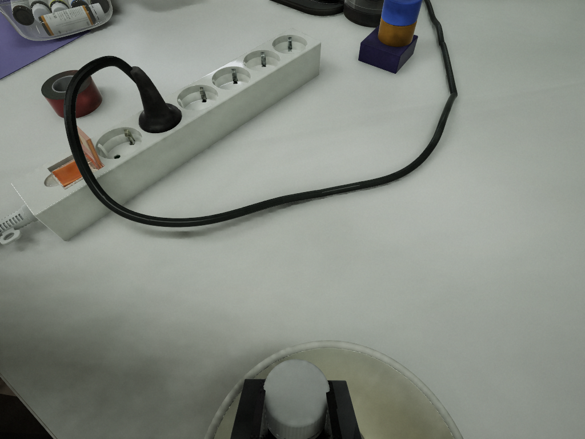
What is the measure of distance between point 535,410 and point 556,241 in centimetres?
13.5

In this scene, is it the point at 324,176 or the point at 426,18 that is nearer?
the point at 324,176

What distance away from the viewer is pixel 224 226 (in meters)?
0.29

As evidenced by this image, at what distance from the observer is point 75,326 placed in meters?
0.24

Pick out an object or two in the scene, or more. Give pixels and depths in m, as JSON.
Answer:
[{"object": "orange block", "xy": [401, 34], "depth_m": 0.378}, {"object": "black cable", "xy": [284, 199], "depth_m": 0.285}, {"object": "white power strip", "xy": [248, 79], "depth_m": 0.350}]

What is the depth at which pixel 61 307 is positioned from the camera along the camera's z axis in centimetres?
24.9

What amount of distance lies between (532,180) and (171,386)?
0.34 metres

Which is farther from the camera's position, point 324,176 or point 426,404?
point 324,176

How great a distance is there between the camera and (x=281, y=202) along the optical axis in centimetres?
28.4

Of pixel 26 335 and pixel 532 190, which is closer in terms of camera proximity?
pixel 26 335

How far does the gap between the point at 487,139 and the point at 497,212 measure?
9.2 cm

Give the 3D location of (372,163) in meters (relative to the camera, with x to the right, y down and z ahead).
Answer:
(0.077, -0.054, 0.323)

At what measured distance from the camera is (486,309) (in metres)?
0.24

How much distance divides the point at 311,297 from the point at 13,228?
239 mm

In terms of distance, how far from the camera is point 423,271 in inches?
10.23

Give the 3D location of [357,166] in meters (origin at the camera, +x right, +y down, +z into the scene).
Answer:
(0.063, -0.051, 0.321)

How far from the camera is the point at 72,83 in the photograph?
23.1 cm

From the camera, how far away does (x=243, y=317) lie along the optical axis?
0.796 ft
